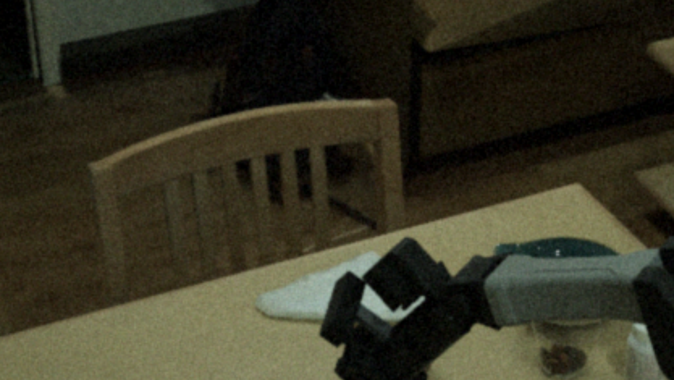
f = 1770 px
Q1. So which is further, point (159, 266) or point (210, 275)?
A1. Probably point (159, 266).

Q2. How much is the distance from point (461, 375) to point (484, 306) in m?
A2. I'd say 0.44 metres.

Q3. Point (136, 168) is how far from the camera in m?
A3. Around 2.52 metres.

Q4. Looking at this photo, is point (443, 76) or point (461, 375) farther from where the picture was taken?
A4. Point (443, 76) sits farther back.

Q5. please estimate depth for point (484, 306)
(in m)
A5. It's 1.82 metres away.

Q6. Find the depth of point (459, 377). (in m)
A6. I'd estimate 2.24 metres.

